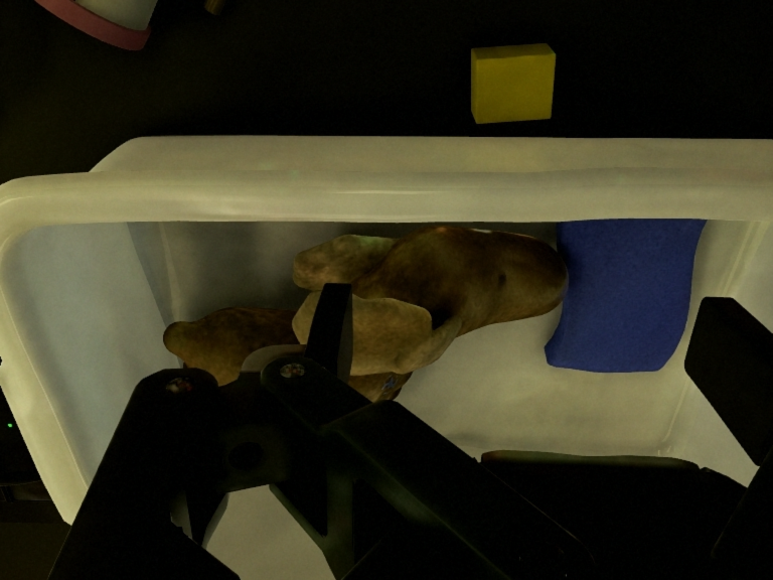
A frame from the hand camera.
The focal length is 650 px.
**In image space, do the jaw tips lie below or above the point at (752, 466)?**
Above

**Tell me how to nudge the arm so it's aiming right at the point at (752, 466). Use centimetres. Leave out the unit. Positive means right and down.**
+16.0, +16.1

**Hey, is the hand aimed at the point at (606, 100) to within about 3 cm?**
No

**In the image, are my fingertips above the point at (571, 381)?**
Yes

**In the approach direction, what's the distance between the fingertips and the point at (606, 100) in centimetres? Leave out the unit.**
14.6

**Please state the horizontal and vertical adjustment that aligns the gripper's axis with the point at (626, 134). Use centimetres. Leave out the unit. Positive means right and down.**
+7.3, -1.1

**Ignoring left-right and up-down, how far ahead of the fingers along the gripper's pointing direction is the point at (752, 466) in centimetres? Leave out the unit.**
12.4

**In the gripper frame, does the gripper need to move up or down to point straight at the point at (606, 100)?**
up

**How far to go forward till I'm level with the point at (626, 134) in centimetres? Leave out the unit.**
15.0

